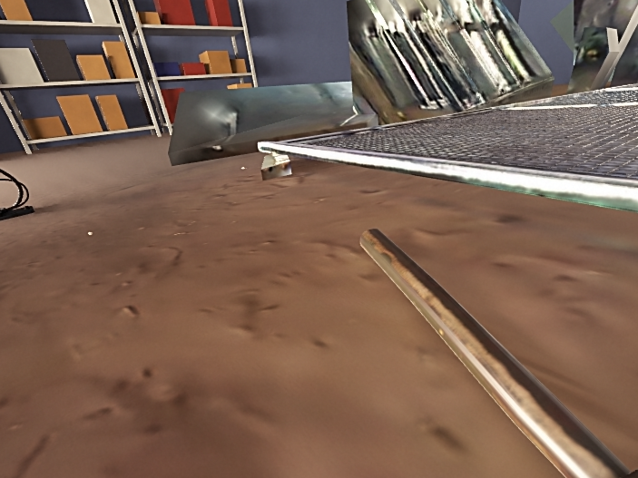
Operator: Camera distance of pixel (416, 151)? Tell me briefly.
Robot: Roughly 85.8 cm from the viewpoint.
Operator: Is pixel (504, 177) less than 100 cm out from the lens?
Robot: yes
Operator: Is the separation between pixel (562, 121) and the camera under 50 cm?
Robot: no
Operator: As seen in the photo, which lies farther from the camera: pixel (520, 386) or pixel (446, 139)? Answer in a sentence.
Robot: Pixel (446, 139) lies farther out.
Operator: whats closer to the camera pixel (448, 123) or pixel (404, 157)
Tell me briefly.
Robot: Pixel (404, 157).
